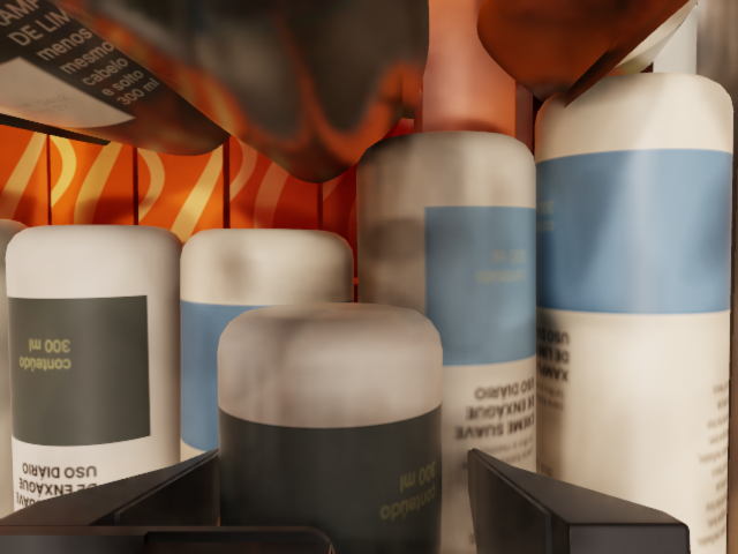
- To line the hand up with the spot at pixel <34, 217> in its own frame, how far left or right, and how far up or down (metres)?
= 0.128 left, 0.086 up
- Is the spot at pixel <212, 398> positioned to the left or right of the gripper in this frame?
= left
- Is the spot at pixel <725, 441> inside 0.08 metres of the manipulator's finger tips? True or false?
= false
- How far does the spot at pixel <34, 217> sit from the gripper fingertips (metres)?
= 0.169
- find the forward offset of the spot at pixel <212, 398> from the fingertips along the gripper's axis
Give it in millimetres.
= 11
